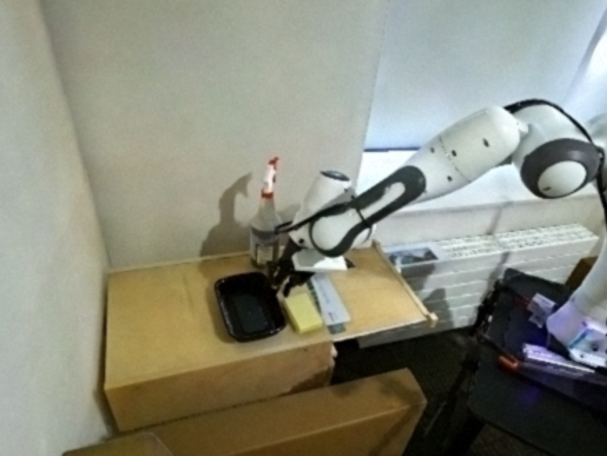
<question>Depth of the yellow sponge at [307, 315] from the viewer?</question>
<answer>I'd estimate 103.6 centimeters.</answer>
<question>Depth of the black tray at [238, 304] from the viewer?</question>
<answer>I'd estimate 107.3 centimeters.</answer>
<question>Depth of pixel [510, 238] from the viewer?</question>
<answer>I'd estimate 167.9 centimeters.</answer>
<question>Depth of the sticker at [421, 256] from the viewer?</question>
<answer>I'd estimate 152.4 centimeters.</answer>
